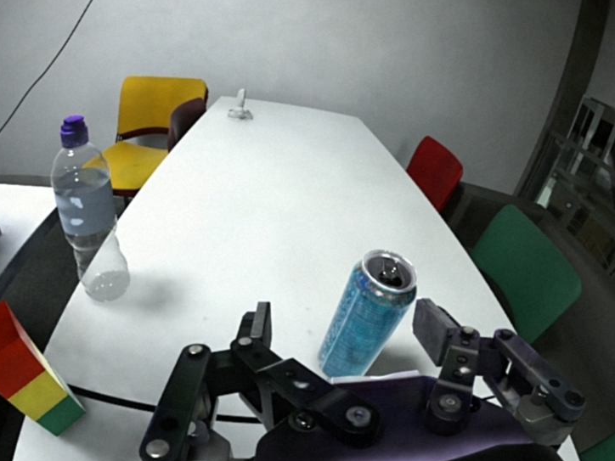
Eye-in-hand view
Does the hand's line of travel pass the blue can at a distance of 4 centimeters or less?
A: Yes B: No
=> B
How much farther forward along the tool axis is the green cube near [72, 407] than the fingertips? No need to be exact.
=> 2 centimeters.
Determine the displacement, expressed in the gripper frame, that brings the fingertips to the clear plastic bottle near [76, 173].
A: right 25 centimeters; up 9 centimeters; forward 11 centimeters B: left 25 centimeters; down 9 centimeters; forward 11 centimeters C: right 25 centimeters; down 9 centimeters; forward 11 centimeters D: left 25 centimeters; up 9 centimeters; forward 11 centimeters
=> D
how far sideways is the green cube near [72, 407] from the tool tip
A: left 25 centimeters B: right 25 centimeters
=> A
Alignment to the spot at [115, 332], two components please: lateral and vertical.
A: left 26 centimeters; down 11 centimeters B: left 26 centimeters; up 11 centimeters C: right 26 centimeters; down 11 centimeters D: right 26 centimeters; up 11 centimeters
=> A
how far is the spot at [89, 387] off the gripper centerline, left or right?
A: left 26 centimeters B: right 26 centimeters
=> A
How far is it from the fingertips to the spot at [317, 230]?
A: 65 centimeters B: 43 centimeters
=> B
How far vertically does the green cube near [72, 407] sit from the gripper's forward line, in the gripper's own frame?
A: up 14 centimeters B: down 14 centimeters
=> B
